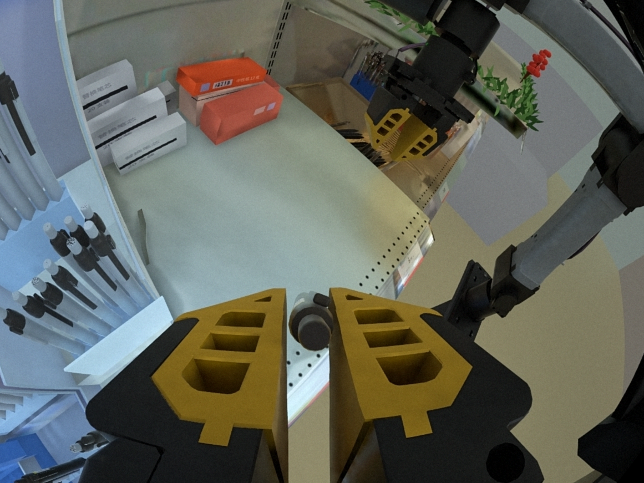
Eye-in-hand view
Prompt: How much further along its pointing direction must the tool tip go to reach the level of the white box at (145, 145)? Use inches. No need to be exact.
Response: ~13 inches.

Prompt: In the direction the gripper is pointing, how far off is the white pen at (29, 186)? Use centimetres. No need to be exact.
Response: ~4 centimetres.

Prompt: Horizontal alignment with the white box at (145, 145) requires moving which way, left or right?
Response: Left.

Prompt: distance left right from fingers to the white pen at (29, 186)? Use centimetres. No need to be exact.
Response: Left by 17 centimetres.

